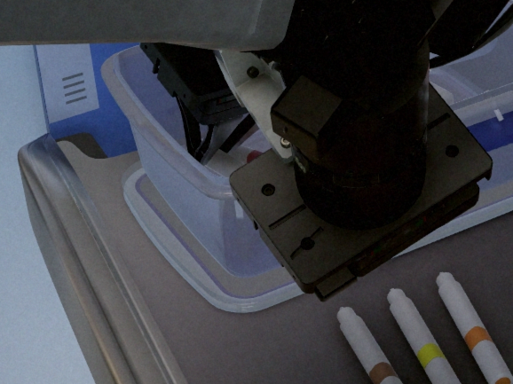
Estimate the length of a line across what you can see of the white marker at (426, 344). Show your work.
Real span ≈ 1.3 cm
Edge pixels: (415, 352), (435, 340)
Apparent span = √((435 − 415)² + (352 − 340)²) = 23 px
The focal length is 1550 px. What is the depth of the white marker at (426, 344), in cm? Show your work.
Depth = focal length × real span ÷ apparent span = 1550 × 1.3 ÷ 23 = 87.6 cm
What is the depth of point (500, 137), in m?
0.927
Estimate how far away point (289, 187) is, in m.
0.681
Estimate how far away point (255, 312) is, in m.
0.923
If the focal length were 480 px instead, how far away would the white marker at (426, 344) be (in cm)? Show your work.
Depth = focal length × real span ÷ apparent span = 480 × 1.3 ÷ 23 = 27.1 cm
